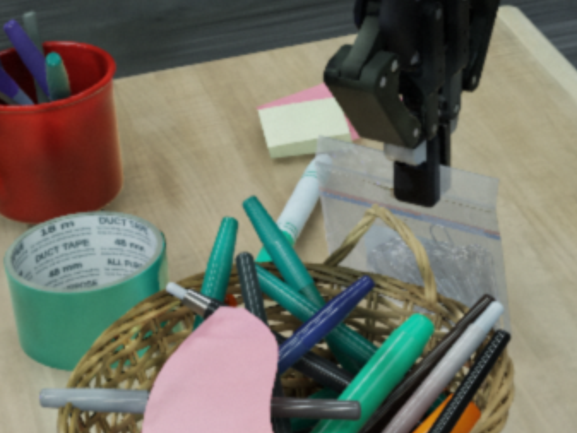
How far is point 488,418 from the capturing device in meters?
0.762

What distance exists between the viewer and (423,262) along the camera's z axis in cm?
83.0

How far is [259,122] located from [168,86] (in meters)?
0.086

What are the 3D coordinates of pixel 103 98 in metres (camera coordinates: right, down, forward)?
(-0.105, -0.067, 1.134)

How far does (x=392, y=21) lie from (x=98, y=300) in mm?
231

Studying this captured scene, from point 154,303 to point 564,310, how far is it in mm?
275

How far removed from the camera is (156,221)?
3.769ft

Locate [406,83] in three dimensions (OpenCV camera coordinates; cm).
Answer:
(5.3, -6.0, 90.5)

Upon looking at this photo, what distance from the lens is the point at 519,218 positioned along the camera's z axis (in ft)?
3.665

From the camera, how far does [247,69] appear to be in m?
1.314

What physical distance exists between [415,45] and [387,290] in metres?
0.114

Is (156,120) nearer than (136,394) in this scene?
No

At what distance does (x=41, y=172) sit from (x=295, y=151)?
0.522 feet

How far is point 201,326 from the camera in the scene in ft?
2.680

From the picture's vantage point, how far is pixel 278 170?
3.904ft

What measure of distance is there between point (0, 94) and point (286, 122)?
0.602 ft

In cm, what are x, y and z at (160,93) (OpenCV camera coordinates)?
(-8.3, -8.0, 129.4)

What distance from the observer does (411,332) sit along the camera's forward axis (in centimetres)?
81.5

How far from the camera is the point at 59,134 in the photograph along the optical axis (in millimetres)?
1121
